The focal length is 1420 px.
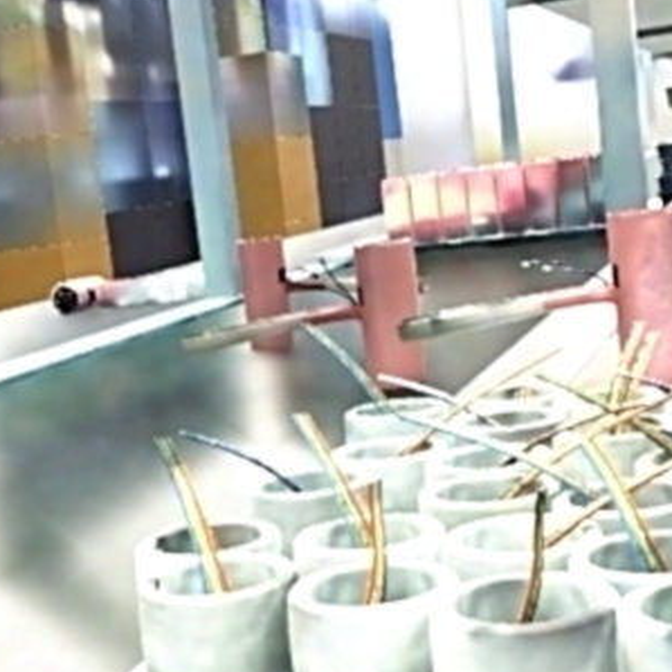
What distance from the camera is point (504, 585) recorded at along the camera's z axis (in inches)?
11.11

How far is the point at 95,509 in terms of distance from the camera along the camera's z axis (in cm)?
65.8

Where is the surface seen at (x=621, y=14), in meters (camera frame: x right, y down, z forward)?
(0.290, -0.328, 1.497)

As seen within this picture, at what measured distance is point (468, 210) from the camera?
2.057 metres

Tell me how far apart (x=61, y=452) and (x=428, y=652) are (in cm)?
57.2

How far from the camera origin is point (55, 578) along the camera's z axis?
543 millimetres

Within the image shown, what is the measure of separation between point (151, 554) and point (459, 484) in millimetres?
87

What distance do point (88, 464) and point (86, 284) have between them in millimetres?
969

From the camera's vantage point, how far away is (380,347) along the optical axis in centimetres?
90.3

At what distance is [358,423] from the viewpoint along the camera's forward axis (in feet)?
1.574

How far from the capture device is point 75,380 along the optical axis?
1135 mm

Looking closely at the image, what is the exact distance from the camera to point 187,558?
32.3 cm

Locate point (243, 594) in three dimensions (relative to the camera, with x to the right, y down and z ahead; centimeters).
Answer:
(-1.9, 5.3, 29.0)

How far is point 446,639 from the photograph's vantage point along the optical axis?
26.1 cm

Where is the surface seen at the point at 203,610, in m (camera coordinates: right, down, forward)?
(-0.027, 0.056, 0.288)

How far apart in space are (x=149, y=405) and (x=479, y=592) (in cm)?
69.6
